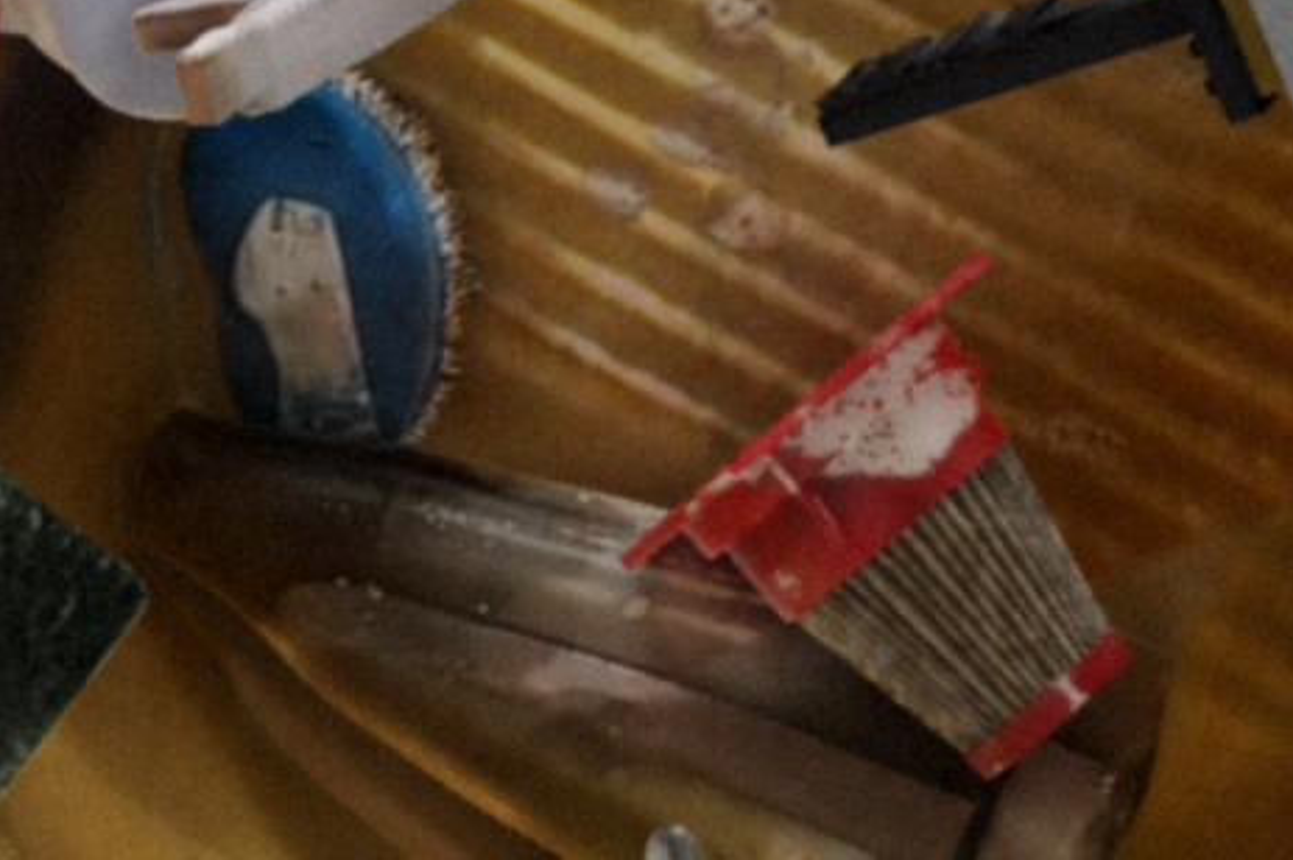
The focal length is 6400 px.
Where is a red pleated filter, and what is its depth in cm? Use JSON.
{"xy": [1006, 629], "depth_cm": 152.6}
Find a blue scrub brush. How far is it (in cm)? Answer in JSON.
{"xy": [316, 356], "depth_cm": 158.3}
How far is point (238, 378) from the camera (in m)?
1.594
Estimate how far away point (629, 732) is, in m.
1.557
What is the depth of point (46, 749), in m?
1.518
